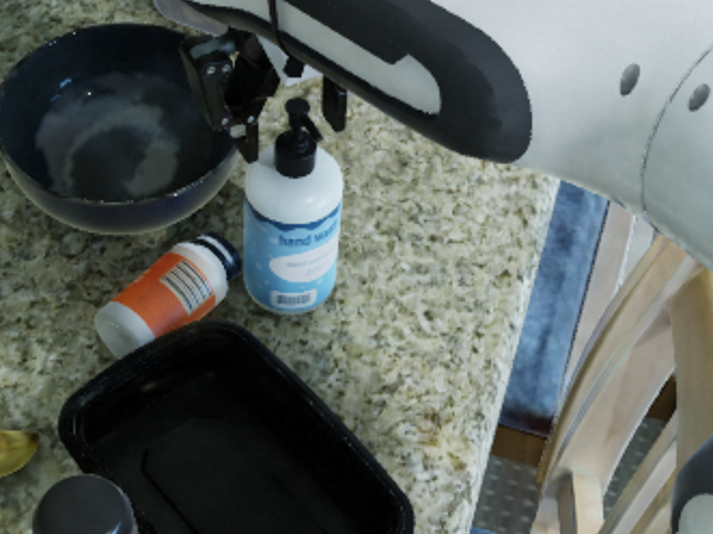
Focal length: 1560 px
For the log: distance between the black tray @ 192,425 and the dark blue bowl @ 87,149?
around 10.2in
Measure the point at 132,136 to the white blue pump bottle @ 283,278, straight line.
around 8.0in
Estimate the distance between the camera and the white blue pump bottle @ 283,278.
around 42.8in
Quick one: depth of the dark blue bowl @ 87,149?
around 47.2in
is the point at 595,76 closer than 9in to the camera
no
